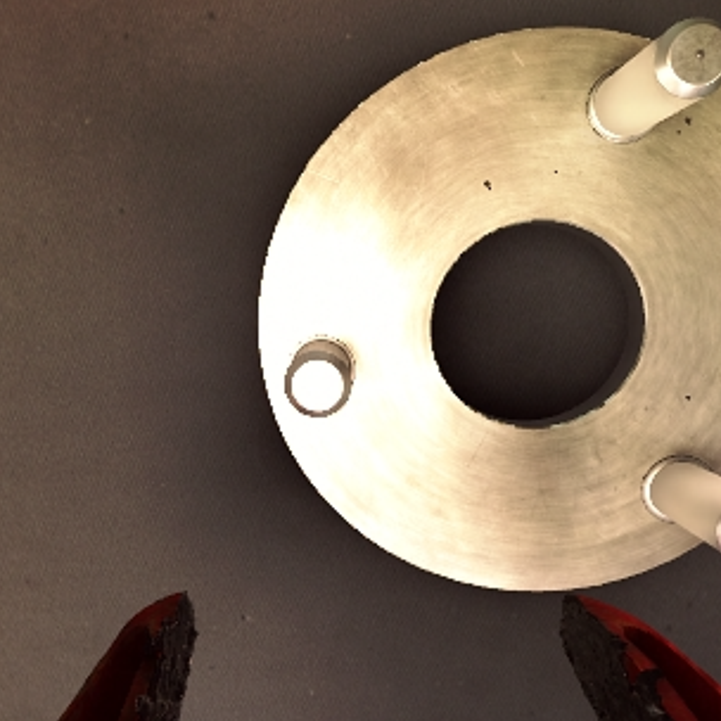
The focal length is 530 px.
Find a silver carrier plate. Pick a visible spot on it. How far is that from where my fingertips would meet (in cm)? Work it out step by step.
Where the fingertips would meet: at (374, 628), depth ≈ 9.4 cm
Silver carrier plate: at (456, 136), depth ≈ 12.7 cm
Forward = object depth - fingertip depth = 12.7 - 9.4 = 3.3 cm
Right of the fingertips ≈ 2.5 cm
Down from the fingertips ≈ -10.1 cm
Total distance = √(forward² + right² + down²) = √(3.3² + 2.5² + (-10.1)²) = 10.9 cm
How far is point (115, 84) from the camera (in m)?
0.14
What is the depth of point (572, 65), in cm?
12.3
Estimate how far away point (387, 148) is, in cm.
12.9
